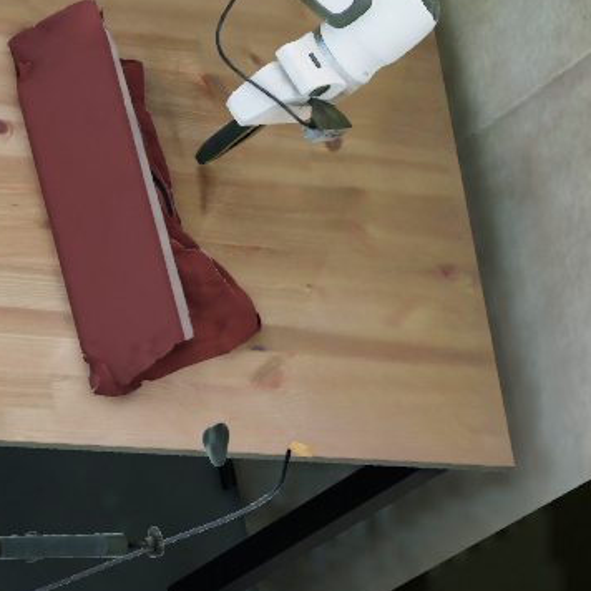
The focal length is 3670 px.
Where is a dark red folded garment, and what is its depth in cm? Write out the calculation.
Location: (115, 211)
Opposite edges: (26, 29), (182, 368)
Size in pixels = √((182 − 26)² + (368 − 29)²) = 373 px
True size ≈ 45.4 cm
Depth = focal length × true size ÷ size in pixels = 3670 × 45.4 ÷ 373 = 446.7 cm
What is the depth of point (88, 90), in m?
4.408
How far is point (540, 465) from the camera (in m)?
4.660
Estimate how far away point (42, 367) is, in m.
4.317
